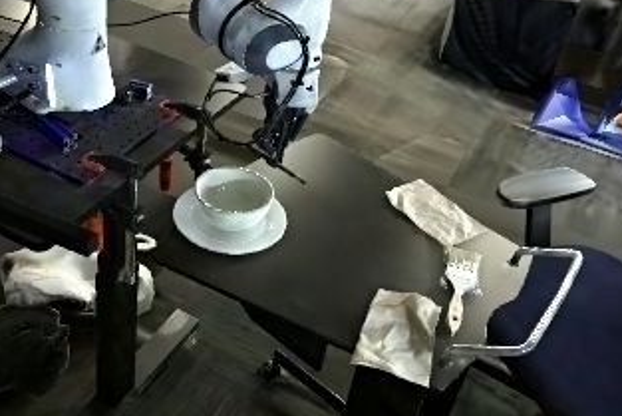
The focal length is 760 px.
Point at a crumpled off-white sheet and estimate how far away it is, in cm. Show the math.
Position in the image: (382, 343)
Endpoints: (364, 322), (435, 344)
Size in the image = √((435 - 364)² + (344 - 322)²) = 74 px
Physical size ≈ 10.4 cm
Distance from the camera = focal length × physical size / size in the image = 760 × 10.4 / 74 = 106.8 cm
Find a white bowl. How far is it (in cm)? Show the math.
Position in the image: (237, 198)
Endpoints: (195, 199), (274, 199)
Size in the image = 274 - 195 = 79 px
Physical size ≈ 12.9 cm
Distance from the camera = focal length × physical size / size in the image = 760 × 12.9 / 79 = 124.1 cm
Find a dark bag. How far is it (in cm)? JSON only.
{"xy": [6, 331], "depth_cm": 183.0}
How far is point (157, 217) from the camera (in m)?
2.400
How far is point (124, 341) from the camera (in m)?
1.621
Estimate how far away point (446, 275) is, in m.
1.211
